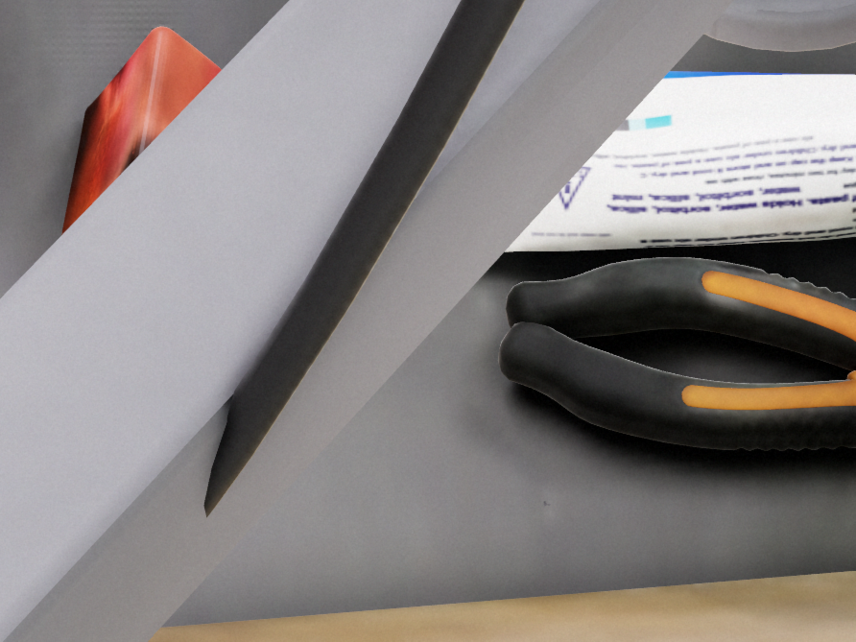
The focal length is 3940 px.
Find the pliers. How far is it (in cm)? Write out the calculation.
Location: (673, 413)
Edge pixels: (673, 443), (690, 257)
Size in the image = sqrt((690 - 673)^2 + (443 - 257)^2) = 187 px
True size: about 4.1 cm
Depth = focal length * true size / size in the image = 3940 * 4.1 / 187 = 86.4 cm
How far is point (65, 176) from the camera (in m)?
0.897
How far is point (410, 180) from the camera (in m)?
0.336
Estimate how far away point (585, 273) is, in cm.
86.0
